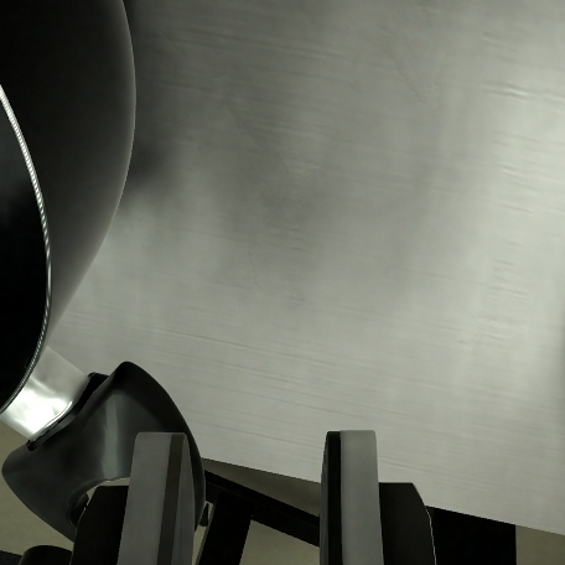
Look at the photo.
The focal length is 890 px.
How far must I push the gripper forward so the fingertips line up with point (524, 82)?
A) 17.5 centimetres
B) 8.1 centimetres
A
Quick one: lateral offset from the jaws to point (32, 169)?
A) right 5.4 centimetres
B) left 5.4 centimetres
B
How big is the sideways gap from the hand to point (524, 82), and which way?
A) right 8.1 centimetres
B) left 8.1 centimetres
A
What's the range from the camera to point (32, 169)?
A) 12.0 centimetres
B) 20.9 centimetres
B
